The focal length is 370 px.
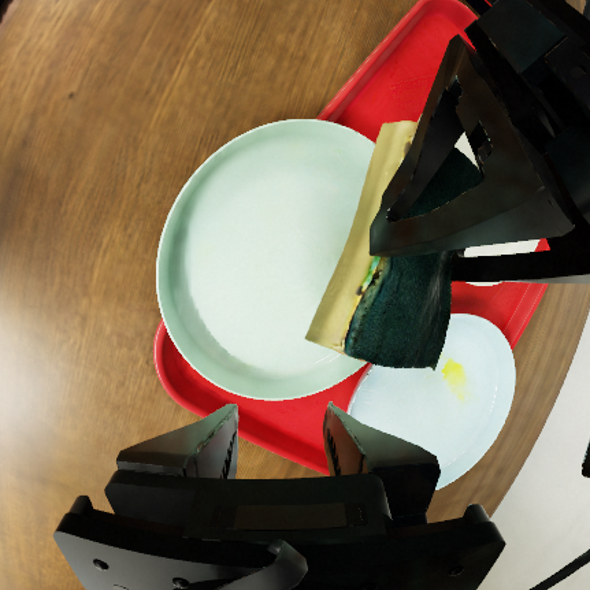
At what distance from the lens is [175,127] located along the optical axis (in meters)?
0.21

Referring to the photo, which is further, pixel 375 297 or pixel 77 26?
pixel 77 26

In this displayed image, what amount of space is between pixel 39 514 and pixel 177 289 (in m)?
0.27

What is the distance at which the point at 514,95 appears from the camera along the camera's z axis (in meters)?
0.07

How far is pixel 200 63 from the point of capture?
204 mm

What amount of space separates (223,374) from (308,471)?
14.6 centimetres

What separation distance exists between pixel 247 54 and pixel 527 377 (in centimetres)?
46.1

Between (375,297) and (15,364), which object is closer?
(375,297)

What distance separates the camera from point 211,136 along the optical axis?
0.722ft

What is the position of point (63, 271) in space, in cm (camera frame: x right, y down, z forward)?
(-15.1, -1.2, 21.0)

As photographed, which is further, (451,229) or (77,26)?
(77,26)

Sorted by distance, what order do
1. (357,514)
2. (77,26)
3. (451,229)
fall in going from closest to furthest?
(357,514)
(451,229)
(77,26)

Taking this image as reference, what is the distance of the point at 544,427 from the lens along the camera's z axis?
1.482ft

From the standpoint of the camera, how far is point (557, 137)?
68mm

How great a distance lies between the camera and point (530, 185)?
2.53 inches

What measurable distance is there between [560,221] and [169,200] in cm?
21.4

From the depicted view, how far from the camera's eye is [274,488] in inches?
3.22

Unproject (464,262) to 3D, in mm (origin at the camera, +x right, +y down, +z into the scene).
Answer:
(71, -12, 143)

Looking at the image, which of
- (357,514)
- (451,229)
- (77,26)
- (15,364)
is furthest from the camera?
(15,364)

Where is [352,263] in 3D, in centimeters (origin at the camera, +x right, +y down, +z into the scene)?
(2.2, -1.2, 13.9)

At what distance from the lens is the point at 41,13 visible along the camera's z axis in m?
0.16

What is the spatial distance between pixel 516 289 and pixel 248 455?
1.010 ft

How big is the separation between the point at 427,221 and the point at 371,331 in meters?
0.04
